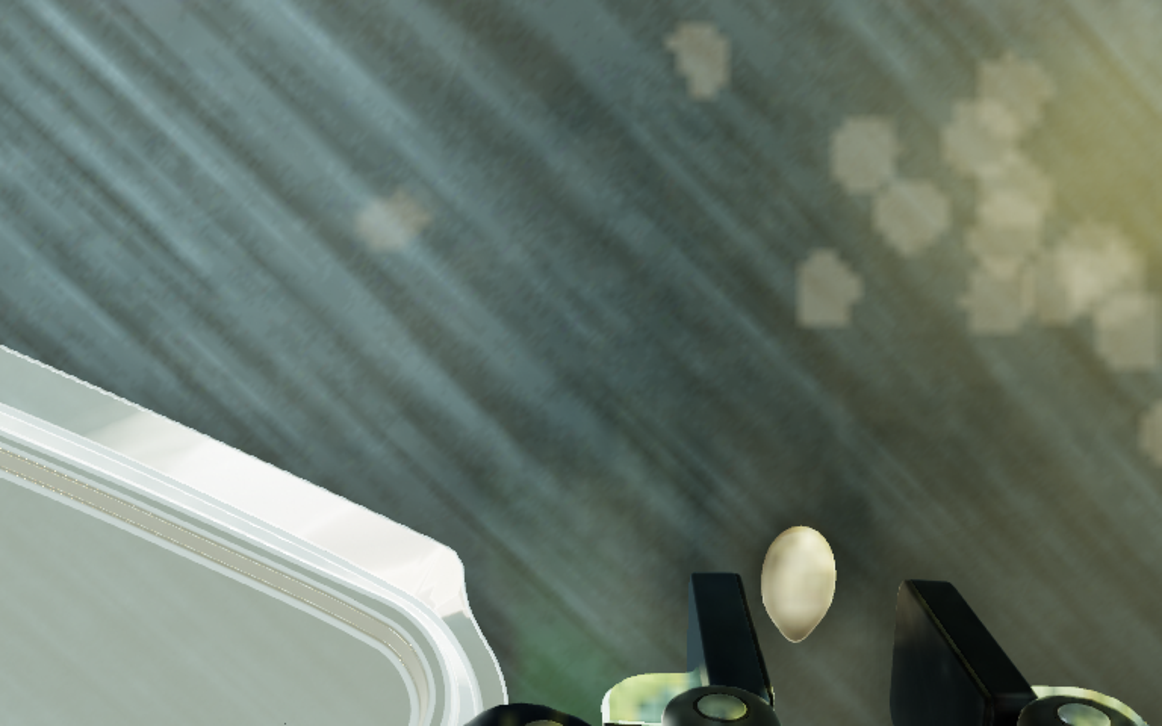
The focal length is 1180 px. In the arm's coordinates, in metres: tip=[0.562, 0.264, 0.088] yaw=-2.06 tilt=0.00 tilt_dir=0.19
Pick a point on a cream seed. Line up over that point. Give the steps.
Cream seed: pixel (802, 583)
Spot straight below the gripper: (796, 592)
Offset right in the picture ≈ 0.001 m
Offset up in the picture ≈ 0.002 m
Picture right, in the arm's axes = (cos(yaw), sin(yaw)) = (cos(-2.06), sin(-2.06)) = (-0.470, -0.883)
Picture up, in the arm's axes = (-sin(yaw), cos(yaw)) = (0.883, -0.470)
Move = offset right * picture right + offset up * picture up = 0.001 * (-0.470, -0.883) + 0.002 * (0.883, -0.470) = (0.001, -0.002) m
New position = tip + move = (0.562, 0.264) + (0.001, -0.002) = (0.563, 0.262) m
Length of the move = sqrt(0.001^2 + (-0.002)^2) = 0.002 m
Lined up already (within 0.02 m)? 0.002 < 0.02, so yes
